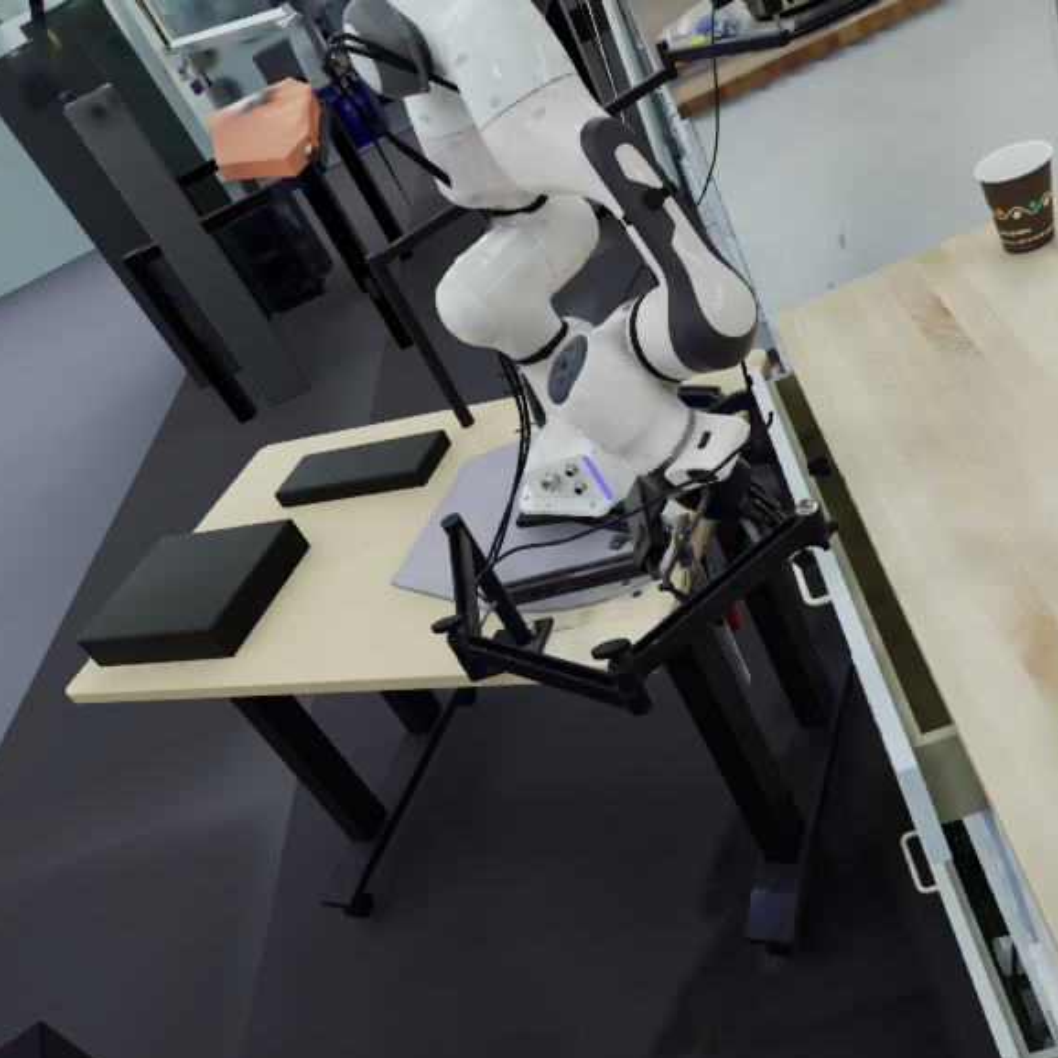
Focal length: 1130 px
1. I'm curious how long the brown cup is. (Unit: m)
0.13 m
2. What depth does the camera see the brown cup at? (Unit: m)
1.36 m
